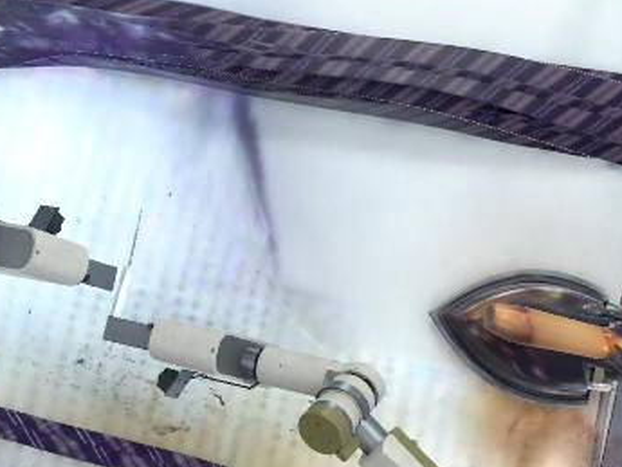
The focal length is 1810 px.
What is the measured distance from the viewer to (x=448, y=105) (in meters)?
2.229

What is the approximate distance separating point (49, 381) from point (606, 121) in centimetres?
77.0

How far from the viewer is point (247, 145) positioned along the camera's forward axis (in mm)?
2233

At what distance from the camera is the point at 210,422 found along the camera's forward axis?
2205 mm

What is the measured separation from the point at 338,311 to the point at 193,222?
8.35 inches

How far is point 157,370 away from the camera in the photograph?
2192mm

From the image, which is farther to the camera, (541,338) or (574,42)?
(574,42)

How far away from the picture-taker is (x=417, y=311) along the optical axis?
89.63 inches

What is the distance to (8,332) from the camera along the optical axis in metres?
2.150

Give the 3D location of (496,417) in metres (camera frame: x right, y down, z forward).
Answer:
(0.235, 0.232, 2.296)

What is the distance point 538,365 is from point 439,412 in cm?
13.7

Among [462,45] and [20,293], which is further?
[462,45]

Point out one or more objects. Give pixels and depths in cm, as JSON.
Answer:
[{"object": "purple striped necktie", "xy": [148, 458], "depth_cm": 218.0}, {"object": "dark clothes iron", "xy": [548, 334], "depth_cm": 217.1}]

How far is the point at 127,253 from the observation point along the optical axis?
2189mm

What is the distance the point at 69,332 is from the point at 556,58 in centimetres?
71.8

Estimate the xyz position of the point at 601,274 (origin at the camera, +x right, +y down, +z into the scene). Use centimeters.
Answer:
(37.4, 5.3, 234.0)

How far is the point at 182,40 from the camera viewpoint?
213.6cm
